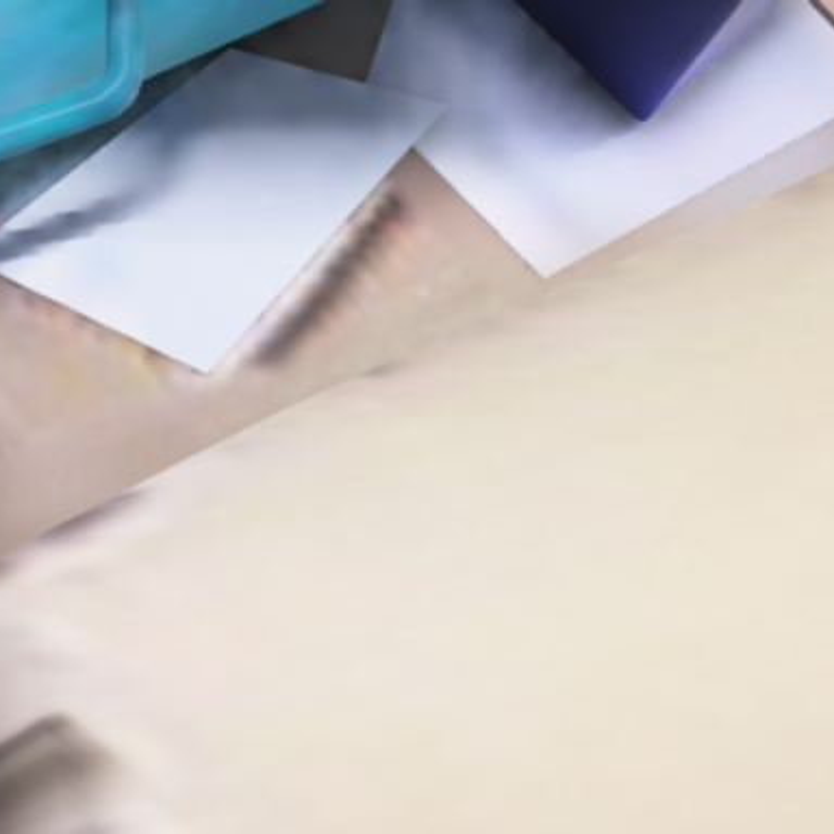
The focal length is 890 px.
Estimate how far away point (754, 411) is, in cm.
20.5
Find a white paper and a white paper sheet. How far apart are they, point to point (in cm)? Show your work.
White paper: pixel (476, 59), depth ≈ 31.8 cm
White paper sheet: pixel (255, 153), depth ≈ 29.8 cm
Offset across the image ≈ 8.8 cm
Depth offset = 31.8 − 29.8 = 2.0 cm
Total distance = √(offset across the image² + depth offset²) = √(8.8² + 2.0²) = 9.0 cm
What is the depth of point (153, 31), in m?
0.284
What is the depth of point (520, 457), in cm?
20.3
